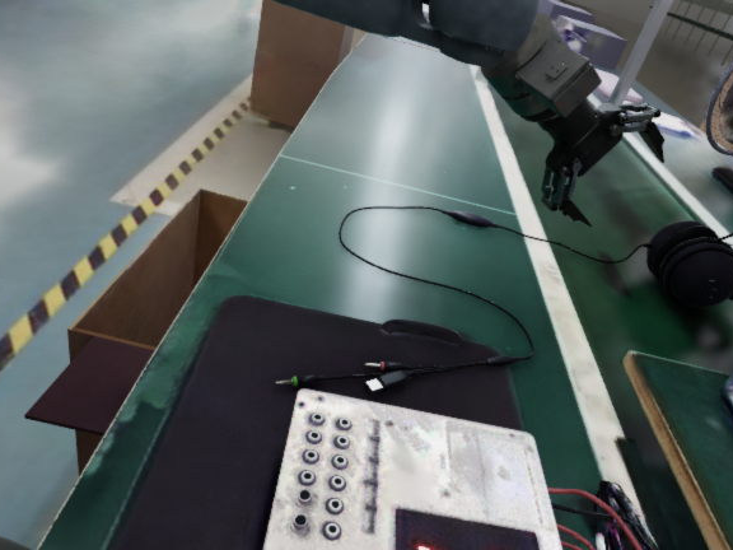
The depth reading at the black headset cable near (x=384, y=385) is 486mm.
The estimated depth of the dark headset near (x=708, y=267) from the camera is 730mm.
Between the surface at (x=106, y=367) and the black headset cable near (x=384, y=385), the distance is 284mm.
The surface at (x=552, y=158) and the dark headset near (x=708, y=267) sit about 324mm from each other.
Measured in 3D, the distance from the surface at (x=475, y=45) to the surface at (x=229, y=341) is 336mm.
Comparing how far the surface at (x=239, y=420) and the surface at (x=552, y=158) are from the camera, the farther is the surface at (x=552, y=158).
